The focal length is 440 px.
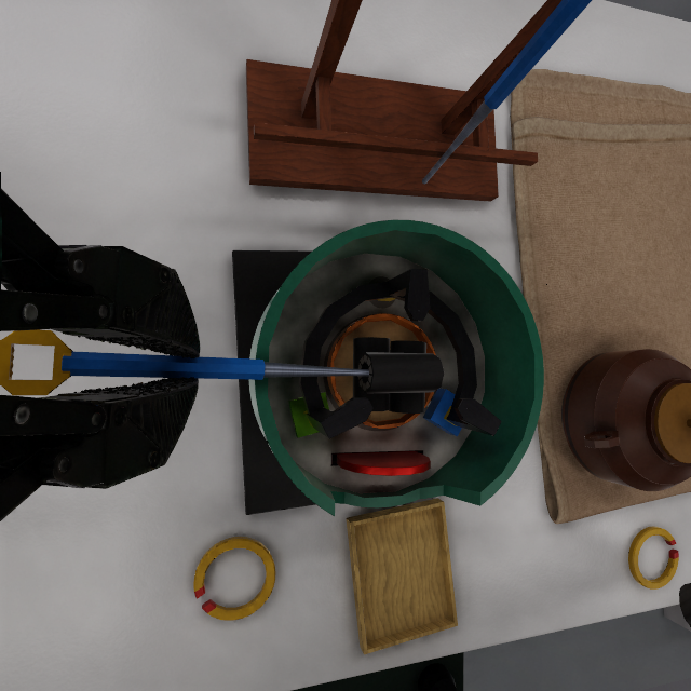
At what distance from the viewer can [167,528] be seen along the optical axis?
0.306 m

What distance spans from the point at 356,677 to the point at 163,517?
0.711 metres

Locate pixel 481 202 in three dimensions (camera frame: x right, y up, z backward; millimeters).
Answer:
(120, 127, -386)

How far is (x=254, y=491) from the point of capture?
0.311 m

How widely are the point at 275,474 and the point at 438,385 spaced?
13.9cm

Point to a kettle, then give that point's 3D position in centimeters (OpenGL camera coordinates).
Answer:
[620,414], at (21.0, -5.3, -33.4)

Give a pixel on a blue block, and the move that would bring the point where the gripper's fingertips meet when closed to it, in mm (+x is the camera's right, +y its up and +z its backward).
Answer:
(441, 395), offset (140, -24, -97)

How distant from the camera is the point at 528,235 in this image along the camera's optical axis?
1.276ft

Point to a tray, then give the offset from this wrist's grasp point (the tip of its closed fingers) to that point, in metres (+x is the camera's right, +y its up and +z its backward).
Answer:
(389, 546), offset (0.109, -0.149, -0.142)

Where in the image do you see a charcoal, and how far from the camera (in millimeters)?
(380, 365), 244 millimeters

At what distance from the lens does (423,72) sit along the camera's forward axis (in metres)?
0.376

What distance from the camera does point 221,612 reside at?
1.009 feet

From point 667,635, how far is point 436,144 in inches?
71.12

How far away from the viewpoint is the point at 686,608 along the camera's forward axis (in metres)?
0.343

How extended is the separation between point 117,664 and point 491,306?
0.349 metres

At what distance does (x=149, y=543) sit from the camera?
0.303 m

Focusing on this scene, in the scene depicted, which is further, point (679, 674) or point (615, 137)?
point (679, 674)

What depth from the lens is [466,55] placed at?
15.29 inches

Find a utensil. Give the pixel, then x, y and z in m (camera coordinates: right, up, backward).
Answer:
(102, 364), at (-0.101, -0.008, -0.181)

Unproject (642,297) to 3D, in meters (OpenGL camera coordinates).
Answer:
(0.283, 0.046, -0.415)

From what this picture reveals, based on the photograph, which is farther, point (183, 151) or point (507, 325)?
point (183, 151)
